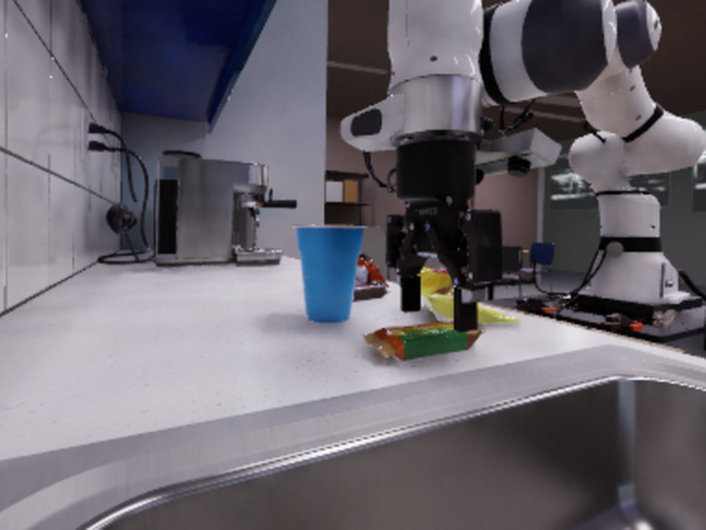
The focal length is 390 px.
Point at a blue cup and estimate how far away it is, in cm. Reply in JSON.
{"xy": [328, 301], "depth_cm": 46.4}
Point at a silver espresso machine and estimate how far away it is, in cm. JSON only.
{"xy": [186, 206], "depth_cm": 102.5}
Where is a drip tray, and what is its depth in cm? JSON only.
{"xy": [262, 258], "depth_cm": 109.9}
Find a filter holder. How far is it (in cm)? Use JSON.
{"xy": [245, 201], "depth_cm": 113.5}
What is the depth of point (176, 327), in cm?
44.0
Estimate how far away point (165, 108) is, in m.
1.679
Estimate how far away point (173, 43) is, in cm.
108.3
